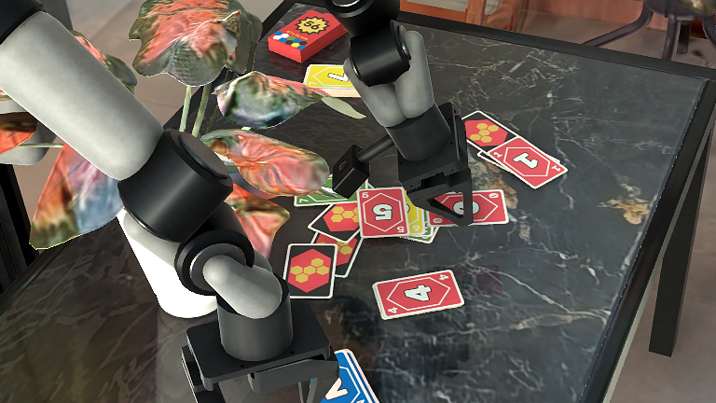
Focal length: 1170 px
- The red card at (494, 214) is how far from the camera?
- 125.9 cm
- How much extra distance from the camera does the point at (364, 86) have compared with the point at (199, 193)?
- 37.2 cm
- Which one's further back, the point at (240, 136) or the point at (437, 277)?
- the point at (437, 277)
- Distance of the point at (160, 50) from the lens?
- 113.7 cm
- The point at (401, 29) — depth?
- 116.0 cm
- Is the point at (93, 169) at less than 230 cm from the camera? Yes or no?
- yes
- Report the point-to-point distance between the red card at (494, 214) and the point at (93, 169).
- 44.9 cm
